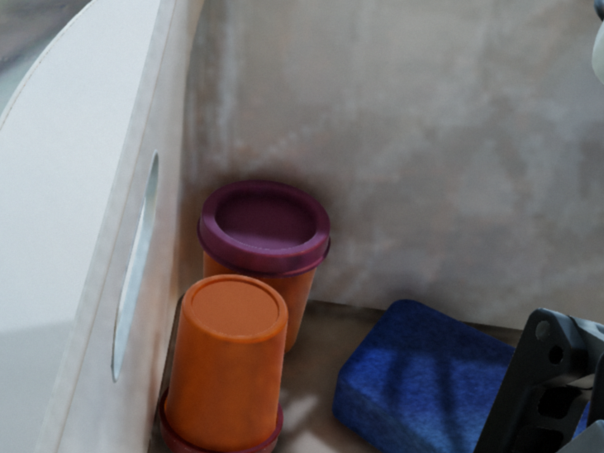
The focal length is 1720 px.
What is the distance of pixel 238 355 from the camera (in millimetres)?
569

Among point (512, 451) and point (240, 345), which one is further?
point (240, 345)

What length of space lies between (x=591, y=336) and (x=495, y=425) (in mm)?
40

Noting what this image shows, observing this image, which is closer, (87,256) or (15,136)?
(87,256)

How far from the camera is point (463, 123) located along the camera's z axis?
0.625 m

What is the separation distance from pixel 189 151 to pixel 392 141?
7.4 centimetres

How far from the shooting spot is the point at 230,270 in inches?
24.28

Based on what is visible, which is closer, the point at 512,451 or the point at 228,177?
the point at 512,451

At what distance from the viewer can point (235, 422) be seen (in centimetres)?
58.6

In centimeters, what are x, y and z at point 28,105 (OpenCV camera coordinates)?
(-12.2, -5.4, 77.0)

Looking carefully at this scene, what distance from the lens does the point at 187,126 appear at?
24.37 inches

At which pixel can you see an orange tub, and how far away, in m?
(221,318), 0.575 m

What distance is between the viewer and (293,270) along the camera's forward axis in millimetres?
611

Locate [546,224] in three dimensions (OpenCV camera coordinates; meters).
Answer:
(0.092, -0.001, 0.647)

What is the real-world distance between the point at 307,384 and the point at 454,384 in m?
0.057

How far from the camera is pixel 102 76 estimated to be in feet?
2.613

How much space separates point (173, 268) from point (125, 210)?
18.1 centimetres

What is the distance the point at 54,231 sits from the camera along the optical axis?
69.9cm
